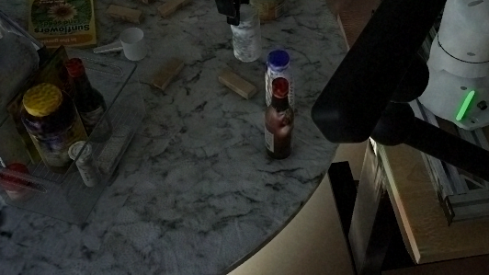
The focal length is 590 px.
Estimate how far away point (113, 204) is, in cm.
95.7
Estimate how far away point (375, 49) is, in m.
0.340
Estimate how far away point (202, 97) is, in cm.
111.2
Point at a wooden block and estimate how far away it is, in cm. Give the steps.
Position in the image: (132, 17)
Edge pixels: (106, 10), (143, 18)
Size in pixels = √((143 − 106)² + (18 − 10)²) = 38 px
Real size ≈ 8.0 cm
Depth = focal length × real size ÷ size in pixels = 590 × 8.0 ÷ 38 = 124.2 cm
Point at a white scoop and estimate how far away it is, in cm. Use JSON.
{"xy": [137, 39], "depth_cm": 118.4}
